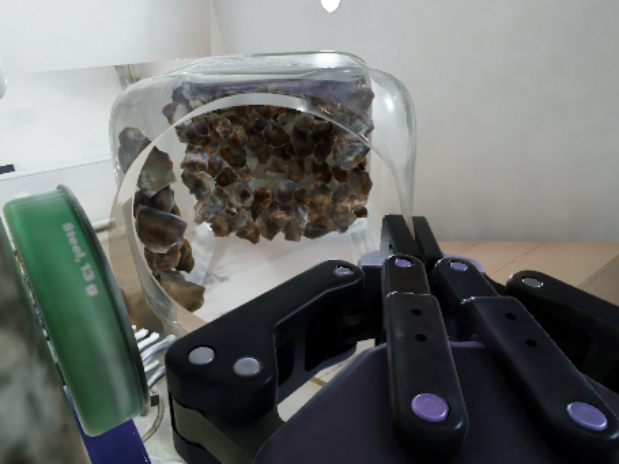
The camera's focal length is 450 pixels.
* **the jagged chunk located at 158,170 depth estimate (cm):** 17
* **pixel 91,411 depth (from camera) (cm):** 11
* **camera depth of pixel 144,197 (cm):** 19
* **Distance (pixel 524,232, the jagged chunk located at 158,170) (cm):** 170
* **pixel 199,403 depth (from camera) (cm):** 9
